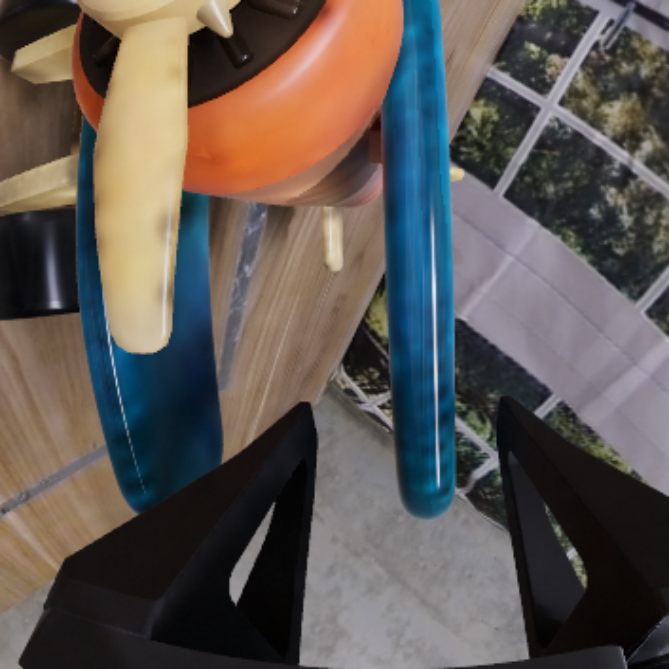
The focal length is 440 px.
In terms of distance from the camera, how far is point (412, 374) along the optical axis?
0.093 metres

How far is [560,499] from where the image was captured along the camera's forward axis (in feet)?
0.207

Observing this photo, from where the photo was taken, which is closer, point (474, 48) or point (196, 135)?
point (196, 135)

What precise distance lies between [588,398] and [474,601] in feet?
1.286

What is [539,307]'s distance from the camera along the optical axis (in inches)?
18.29

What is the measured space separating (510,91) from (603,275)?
22.1 cm

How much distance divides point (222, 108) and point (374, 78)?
3.0 cm

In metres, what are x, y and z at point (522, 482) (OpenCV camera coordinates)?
(0.043, 0.036, 0.094)

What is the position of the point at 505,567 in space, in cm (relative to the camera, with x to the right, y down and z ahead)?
(27.9, 40.9, 65.3)

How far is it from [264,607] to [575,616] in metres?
0.065

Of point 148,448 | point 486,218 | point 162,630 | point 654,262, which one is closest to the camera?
point 162,630

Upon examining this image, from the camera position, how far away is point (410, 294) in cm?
8.9

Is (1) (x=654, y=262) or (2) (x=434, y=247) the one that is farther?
(1) (x=654, y=262)

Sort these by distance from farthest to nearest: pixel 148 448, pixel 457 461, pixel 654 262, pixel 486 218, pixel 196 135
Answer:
pixel 457 461, pixel 486 218, pixel 654 262, pixel 148 448, pixel 196 135

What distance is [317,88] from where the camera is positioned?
0.224ft

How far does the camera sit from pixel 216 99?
2.60 inches

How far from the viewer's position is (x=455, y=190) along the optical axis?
0.482 m

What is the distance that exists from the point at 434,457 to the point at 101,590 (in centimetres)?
7.4

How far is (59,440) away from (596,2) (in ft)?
2.064

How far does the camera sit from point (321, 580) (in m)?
0.571

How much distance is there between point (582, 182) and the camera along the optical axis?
377 mm

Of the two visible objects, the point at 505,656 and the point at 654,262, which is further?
the point at 505,656

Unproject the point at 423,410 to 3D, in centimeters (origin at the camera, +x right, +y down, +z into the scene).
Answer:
(1.9, 1.7, 9.4)
